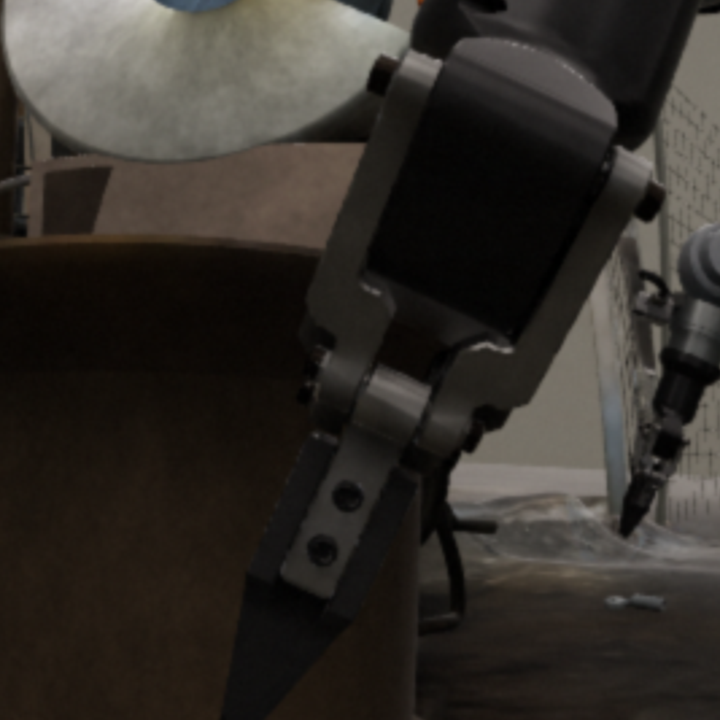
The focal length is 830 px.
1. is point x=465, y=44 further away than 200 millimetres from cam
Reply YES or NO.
NO.
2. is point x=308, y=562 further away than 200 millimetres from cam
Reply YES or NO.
NO.
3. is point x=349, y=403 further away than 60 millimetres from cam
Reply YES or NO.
YES.
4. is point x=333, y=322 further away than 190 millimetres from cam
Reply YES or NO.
NO.
